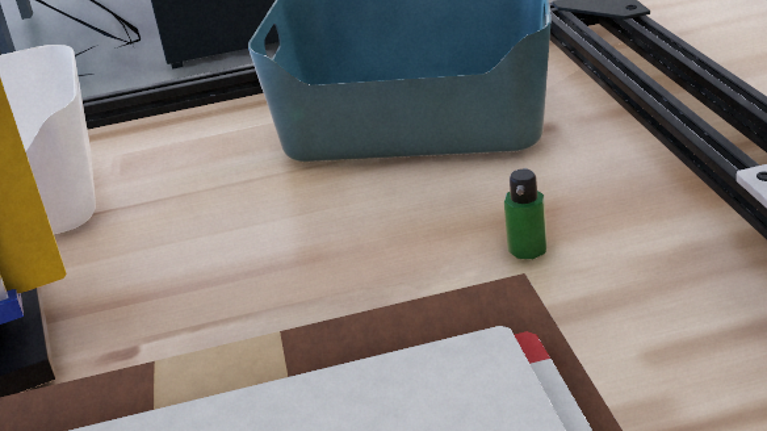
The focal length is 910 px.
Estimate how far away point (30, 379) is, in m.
0.442
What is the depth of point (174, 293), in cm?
50.0
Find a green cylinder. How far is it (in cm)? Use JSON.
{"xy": [528, 214], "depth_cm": 47.0}
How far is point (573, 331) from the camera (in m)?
0.430
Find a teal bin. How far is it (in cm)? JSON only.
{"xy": [464, 72], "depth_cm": 69.0}
